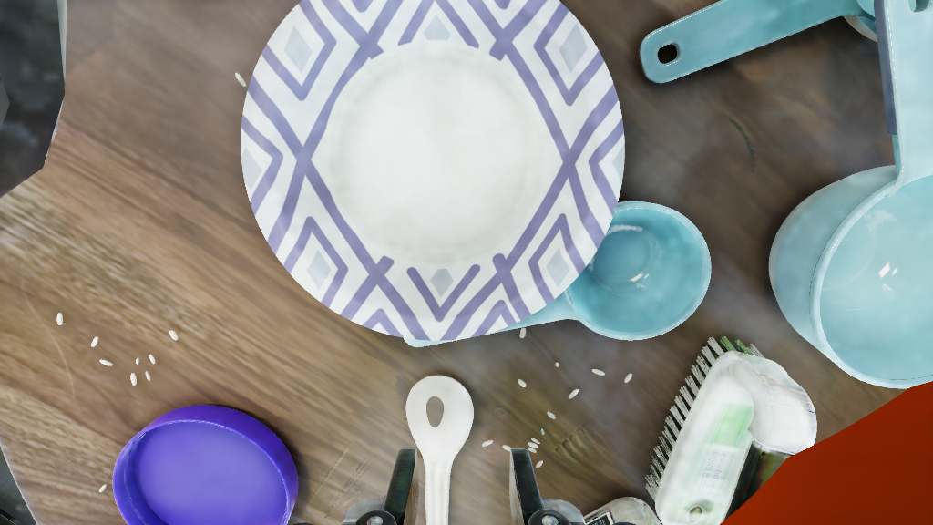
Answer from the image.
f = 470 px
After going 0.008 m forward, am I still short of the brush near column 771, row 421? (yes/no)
yes
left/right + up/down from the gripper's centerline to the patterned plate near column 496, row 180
right 0.015 m / up 0.110 m
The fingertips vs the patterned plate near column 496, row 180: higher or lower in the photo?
lower
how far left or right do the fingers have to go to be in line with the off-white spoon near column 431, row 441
left 0.019 m
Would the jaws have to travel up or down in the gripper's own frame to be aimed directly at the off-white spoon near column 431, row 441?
down
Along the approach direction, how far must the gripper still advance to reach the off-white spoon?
0.082 m
